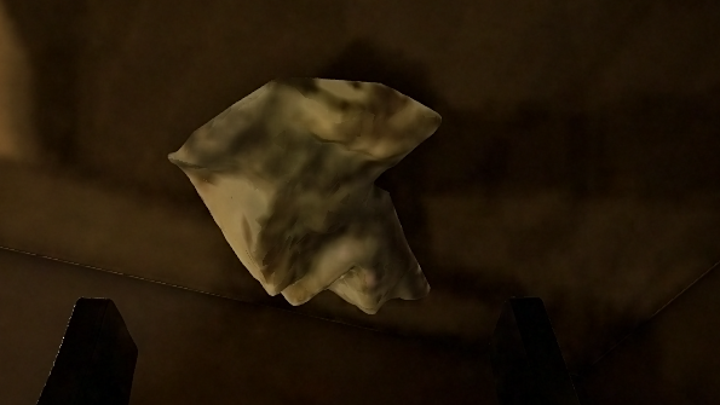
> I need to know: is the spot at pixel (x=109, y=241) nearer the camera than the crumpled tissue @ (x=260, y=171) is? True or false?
false
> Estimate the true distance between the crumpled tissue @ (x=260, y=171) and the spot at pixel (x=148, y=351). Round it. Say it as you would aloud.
eight centimetres
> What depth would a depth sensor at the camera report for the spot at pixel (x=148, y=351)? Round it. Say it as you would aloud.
sixteen centimetres
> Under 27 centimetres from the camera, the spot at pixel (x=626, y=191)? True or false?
true
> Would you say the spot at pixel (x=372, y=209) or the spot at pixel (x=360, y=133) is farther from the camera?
the spot at pixel (x=372, y=209)
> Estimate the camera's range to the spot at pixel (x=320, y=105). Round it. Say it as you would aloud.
eleven centimetres
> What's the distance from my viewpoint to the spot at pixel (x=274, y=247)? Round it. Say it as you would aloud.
thirteen centimetres
